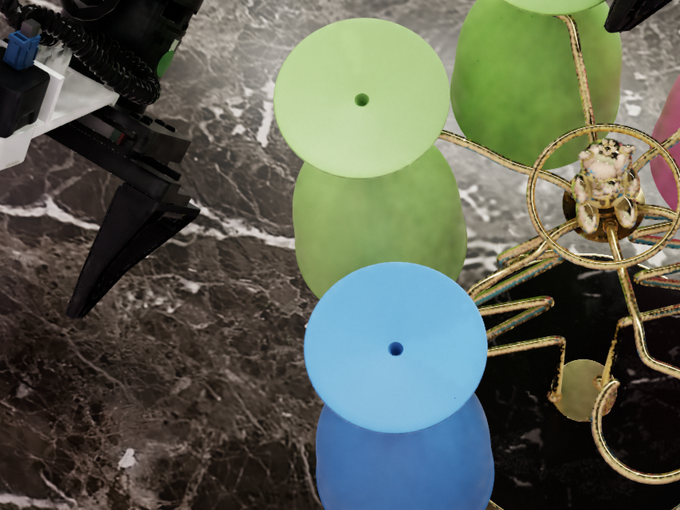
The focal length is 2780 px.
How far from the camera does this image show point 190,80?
5.012ft

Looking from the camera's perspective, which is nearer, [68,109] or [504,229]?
[68,109]

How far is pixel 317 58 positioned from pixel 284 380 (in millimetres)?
308

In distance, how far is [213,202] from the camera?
4.923 feet

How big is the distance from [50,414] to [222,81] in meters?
0.210

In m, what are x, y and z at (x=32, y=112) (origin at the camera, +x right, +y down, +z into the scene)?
(-0.140, -0.065, 1.268)

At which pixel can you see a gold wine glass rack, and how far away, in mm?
(586, 357), 1439 mm

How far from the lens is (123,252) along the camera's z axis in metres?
1.361

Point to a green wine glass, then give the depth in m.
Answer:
[327,109], 1.185 m

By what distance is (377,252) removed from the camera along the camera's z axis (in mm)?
1261

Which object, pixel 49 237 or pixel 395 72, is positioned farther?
pixel 49 237

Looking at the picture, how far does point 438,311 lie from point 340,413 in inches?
2.35

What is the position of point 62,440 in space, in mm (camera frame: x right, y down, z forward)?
(-145, 97, 1454)

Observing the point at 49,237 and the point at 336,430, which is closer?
the point at 336,430

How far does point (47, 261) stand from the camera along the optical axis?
4.893 ft

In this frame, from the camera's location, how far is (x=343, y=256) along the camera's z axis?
1.268 meters

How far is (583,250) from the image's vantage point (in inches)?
58.35

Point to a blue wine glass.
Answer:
(402,374)

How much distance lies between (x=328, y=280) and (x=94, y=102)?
0.138 metres

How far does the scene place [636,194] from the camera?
1160mm
